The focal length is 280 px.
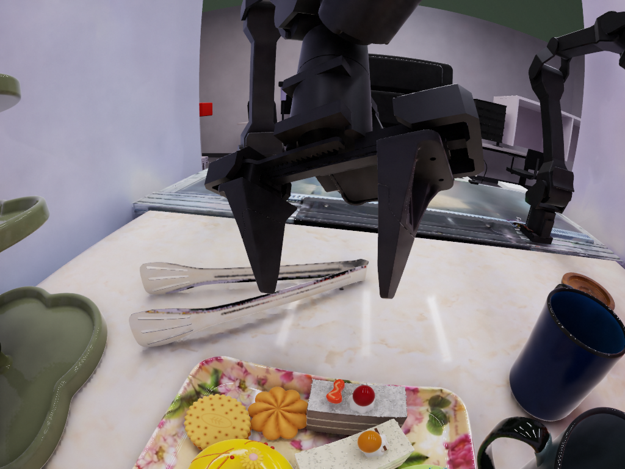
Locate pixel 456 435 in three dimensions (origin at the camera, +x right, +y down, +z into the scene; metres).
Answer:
(0.103, 0.143, 0.146)

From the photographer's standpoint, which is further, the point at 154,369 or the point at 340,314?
the point at 340,314

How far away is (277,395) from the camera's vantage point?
181 millimetres

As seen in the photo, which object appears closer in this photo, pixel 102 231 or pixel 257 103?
pixel 257 103

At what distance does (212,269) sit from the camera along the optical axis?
30.4 centimetres

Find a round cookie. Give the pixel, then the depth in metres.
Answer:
(214, 422), 0.152 metres

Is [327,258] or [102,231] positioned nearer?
[327,258]

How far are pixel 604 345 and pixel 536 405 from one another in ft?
0.281

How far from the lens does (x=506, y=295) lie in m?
0.311

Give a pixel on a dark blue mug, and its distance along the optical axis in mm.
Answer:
[591,328], 158 mm

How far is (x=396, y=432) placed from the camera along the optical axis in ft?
0.443

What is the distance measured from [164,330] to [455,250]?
42.9 cm

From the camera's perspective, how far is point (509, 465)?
11.9 cm

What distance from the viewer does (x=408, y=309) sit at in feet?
0.965

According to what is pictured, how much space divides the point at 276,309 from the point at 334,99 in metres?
0.217

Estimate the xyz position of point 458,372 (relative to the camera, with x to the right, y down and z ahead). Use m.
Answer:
(0.133, 0.125, 0.211)

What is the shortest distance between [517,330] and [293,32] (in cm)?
38.8

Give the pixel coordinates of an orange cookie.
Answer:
[280, 420]

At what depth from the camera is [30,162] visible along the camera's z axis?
28.4cm

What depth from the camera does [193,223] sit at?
48.5 centimetres
